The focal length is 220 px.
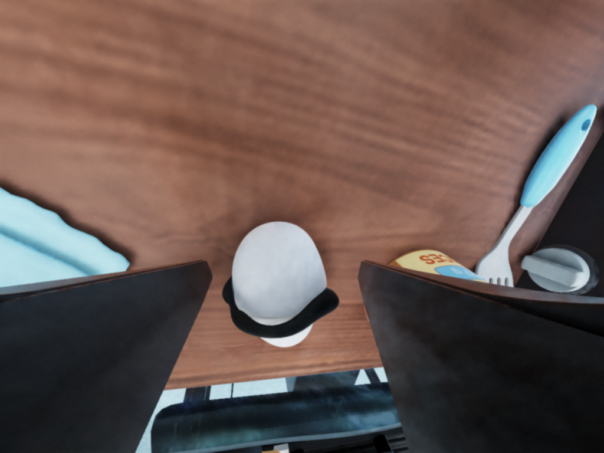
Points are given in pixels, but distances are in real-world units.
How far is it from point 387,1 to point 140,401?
151 millimetres

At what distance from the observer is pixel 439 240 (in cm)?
13.4

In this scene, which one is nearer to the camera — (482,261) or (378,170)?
(378,170)

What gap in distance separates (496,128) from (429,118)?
0.135ft

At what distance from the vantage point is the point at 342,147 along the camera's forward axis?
0.326 feet

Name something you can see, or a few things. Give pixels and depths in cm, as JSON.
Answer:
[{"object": "white egg", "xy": [288, 263], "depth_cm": 7.6}, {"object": "spatula", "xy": [547, 179], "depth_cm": 12.2}]

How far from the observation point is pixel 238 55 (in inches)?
3.09

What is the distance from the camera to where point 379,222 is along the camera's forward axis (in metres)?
0.119

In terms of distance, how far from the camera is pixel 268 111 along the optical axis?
8.7 cm

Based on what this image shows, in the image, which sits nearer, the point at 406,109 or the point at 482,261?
the point at 406,109

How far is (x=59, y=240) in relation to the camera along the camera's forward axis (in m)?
0.085

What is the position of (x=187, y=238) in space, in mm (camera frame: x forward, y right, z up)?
(100, -51, -5)

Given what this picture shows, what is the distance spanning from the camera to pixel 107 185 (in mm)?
85

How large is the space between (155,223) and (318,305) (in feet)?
0.246

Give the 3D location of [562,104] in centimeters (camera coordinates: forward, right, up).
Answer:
(11.6, 13.5, 6.3)

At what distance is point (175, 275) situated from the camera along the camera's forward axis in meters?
0.074

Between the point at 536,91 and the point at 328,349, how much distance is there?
18.2 centimetres

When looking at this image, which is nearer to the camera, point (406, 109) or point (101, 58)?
point (101, 58)
